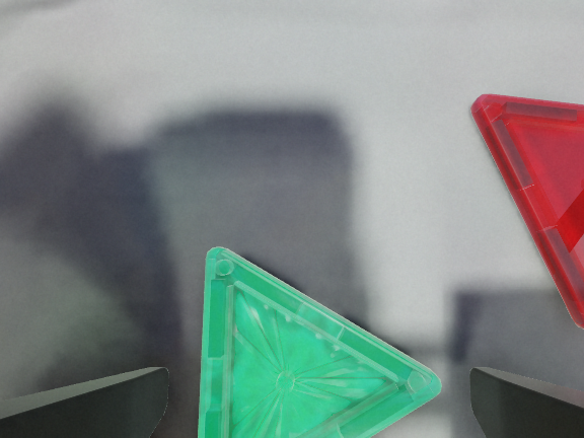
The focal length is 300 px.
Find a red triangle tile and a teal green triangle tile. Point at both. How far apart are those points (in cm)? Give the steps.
Red triangle tile: pixel (561, 175), depth ≈ 8.3 cm
Teal green triangle tile: pixel (312, 355), depth ≈ 7.8 cm
Difference in the image plane ≈ 8.4 cm
Depth difference = 8.3 - 7.8 = 0.5 cm
Total distance = sqrt(difference in the image plane^2 + depth difference^2) = sqrt(8.4^2 + 0.5^2) = 8.4 cm
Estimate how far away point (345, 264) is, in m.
0.086
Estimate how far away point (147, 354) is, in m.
0.083
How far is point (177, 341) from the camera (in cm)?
8.4
